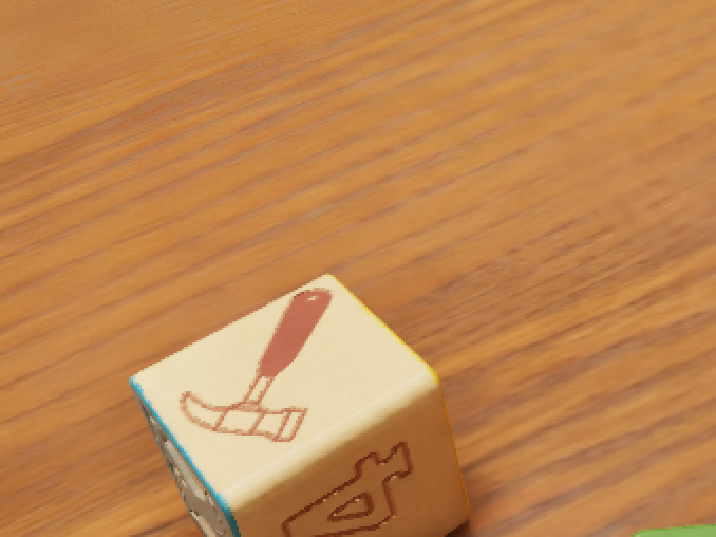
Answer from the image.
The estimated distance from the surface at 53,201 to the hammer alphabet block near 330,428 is 0.128 m.
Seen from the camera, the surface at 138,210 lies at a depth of 0.249 m.
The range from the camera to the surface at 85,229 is 0.247 m.
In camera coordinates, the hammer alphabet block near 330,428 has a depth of 0.147 m.
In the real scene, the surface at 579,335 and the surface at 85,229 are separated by 0.105 m, point to point.
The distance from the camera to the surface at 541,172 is 0.231 m.
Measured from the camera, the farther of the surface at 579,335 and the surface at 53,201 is the surface at 53,201.
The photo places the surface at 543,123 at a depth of 0.245 m.
